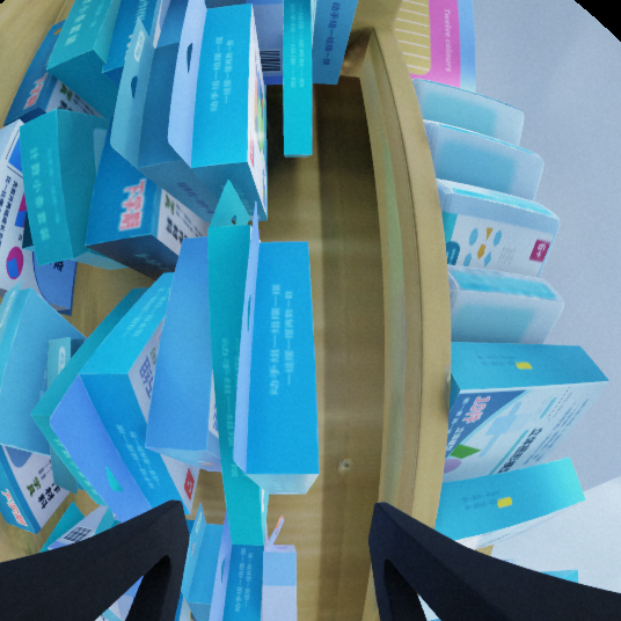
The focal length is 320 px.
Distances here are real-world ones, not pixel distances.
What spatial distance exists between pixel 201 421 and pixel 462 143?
0.287 m

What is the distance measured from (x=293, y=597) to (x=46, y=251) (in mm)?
260

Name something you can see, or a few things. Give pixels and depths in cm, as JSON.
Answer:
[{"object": "slim teal box", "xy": [299, 122], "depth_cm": 19.3}, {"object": "light blue box", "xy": [12, 389], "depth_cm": 10.4}]

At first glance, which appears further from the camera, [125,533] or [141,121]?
[141,121]

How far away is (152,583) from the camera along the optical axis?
44mm

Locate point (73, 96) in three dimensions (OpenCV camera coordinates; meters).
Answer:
(-0.174, -0.177, 0.159)

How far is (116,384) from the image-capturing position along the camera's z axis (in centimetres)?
11.0

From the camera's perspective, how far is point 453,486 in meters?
0.225

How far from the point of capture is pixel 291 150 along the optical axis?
0.201 meters

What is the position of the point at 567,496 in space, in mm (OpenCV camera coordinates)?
(264, 168, 205)

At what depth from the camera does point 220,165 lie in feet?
0.421

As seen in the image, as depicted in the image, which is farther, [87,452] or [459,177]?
[459,177]

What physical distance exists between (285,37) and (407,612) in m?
0.280

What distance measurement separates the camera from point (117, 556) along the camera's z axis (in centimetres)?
3.2

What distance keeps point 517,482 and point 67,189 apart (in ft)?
1.335

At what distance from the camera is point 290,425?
0.108m

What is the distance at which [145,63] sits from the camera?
11.4cm

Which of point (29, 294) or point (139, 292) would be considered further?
point (139, 292)
